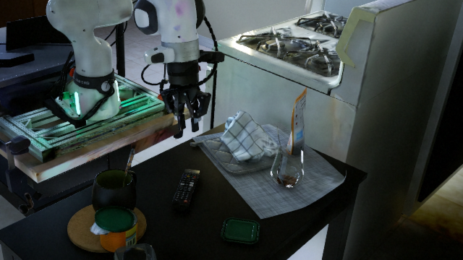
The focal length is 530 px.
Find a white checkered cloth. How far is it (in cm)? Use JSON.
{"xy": [246, 147], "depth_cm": 155.6}
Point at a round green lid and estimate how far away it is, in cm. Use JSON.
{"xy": [116, 214], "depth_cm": 119.2}
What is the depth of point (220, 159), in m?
1.55
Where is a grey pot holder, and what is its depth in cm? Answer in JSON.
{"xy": [226, 159], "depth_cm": 155.7}
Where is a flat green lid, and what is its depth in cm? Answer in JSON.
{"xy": [244, 229], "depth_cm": 129.0}
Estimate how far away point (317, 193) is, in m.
1.43
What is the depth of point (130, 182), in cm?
123.3
